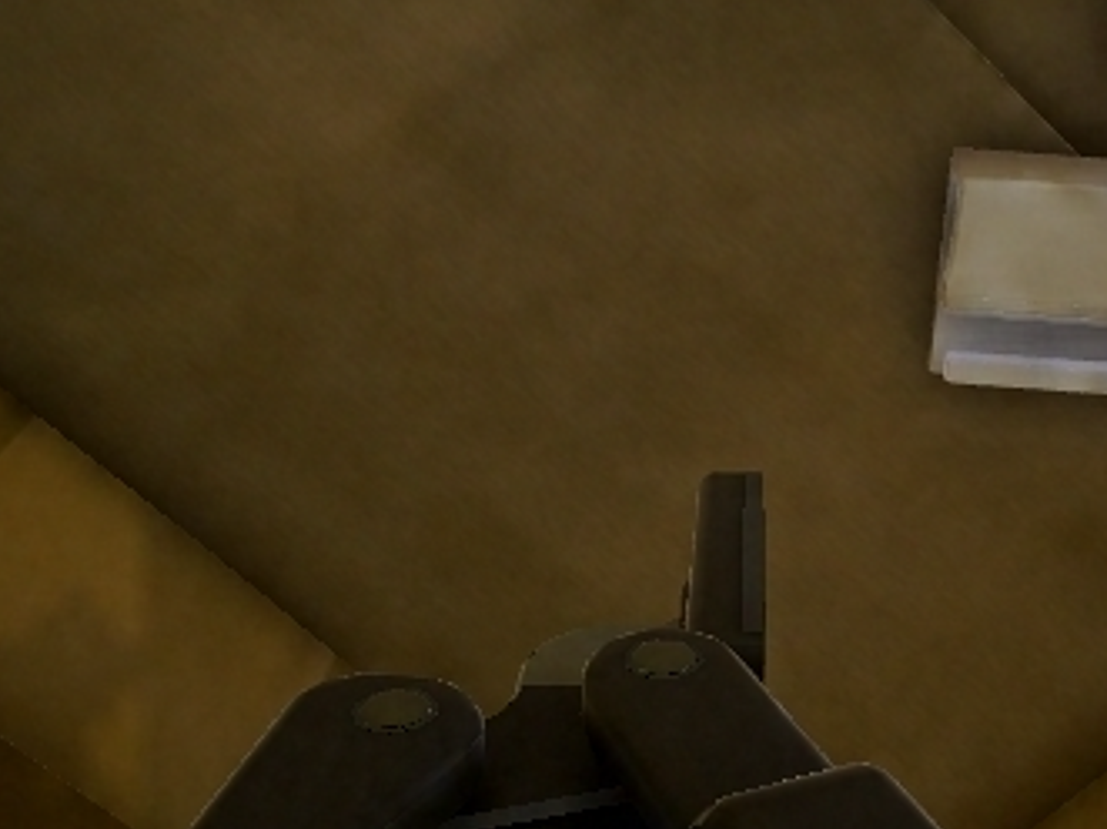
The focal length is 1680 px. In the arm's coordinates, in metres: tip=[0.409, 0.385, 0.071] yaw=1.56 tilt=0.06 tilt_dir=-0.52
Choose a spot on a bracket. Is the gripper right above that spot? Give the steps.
Bracket: pixel (1095, 279)
Where the gripper would land: (971, 205)
Gap right in the picture ≈ 0.022 m
Gap up in the picture ≈ -0.014 m
Picture right, in the arm's axes = (cos(yaw), sin(yaw)) = (cos(1.56), sin(1.56)) = (0.011, 1.000)
Picture up, in the arm's axes = (-sin(yaw), cos(yaw)) = (-1.000, 0.011)
Move = gap right × picture right + gap up × picture up = 0.022 × (0.011, 1.000) + (-0.014) × (-1.000, 0.011) = (0.014, 0.022) m
Goal = tip + move = (0.409, 0.385) + (0.014, 0.022) = (0.423, 0.407) m
Distance to move = √(0.014² + 0.022²) = 0.026 m
Lined up (within 0.02 m)? 0.026 ≥ 0.02, so no
